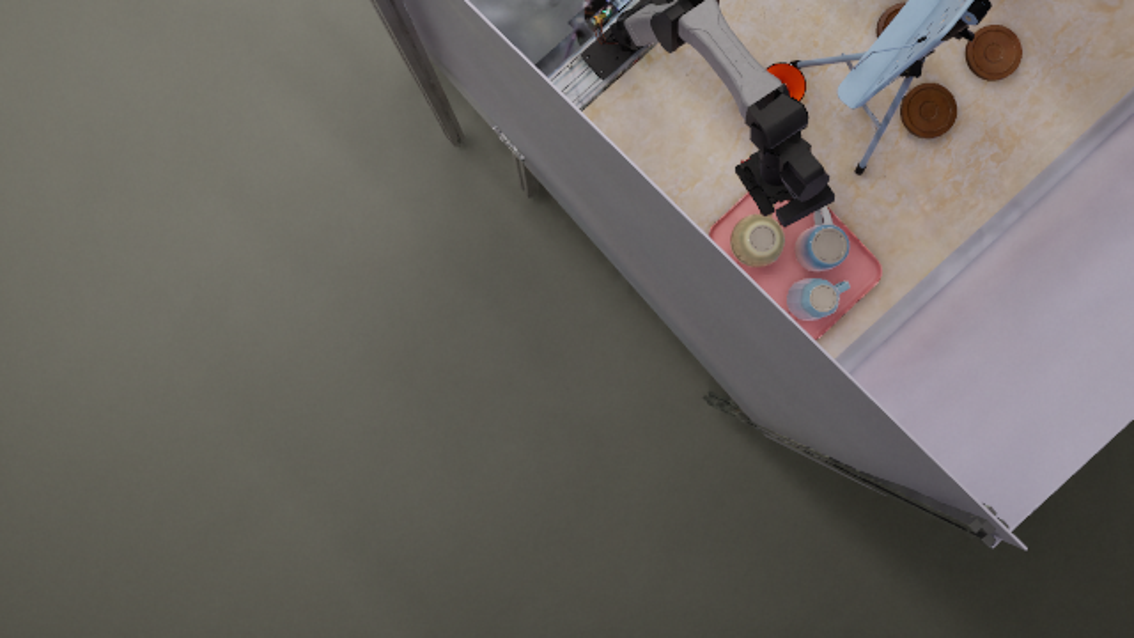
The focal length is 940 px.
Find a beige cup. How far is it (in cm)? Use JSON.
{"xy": [753, 250], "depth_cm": 179.3}
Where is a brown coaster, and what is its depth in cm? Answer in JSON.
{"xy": [998, 50], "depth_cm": 189.2}
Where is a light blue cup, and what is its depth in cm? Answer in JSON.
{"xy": [803, 305], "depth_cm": 178.6}
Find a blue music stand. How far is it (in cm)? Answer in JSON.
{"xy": [904, 41], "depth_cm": 143.1}
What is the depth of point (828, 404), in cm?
115.3
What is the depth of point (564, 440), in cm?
263.6
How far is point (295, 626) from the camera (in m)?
2.618
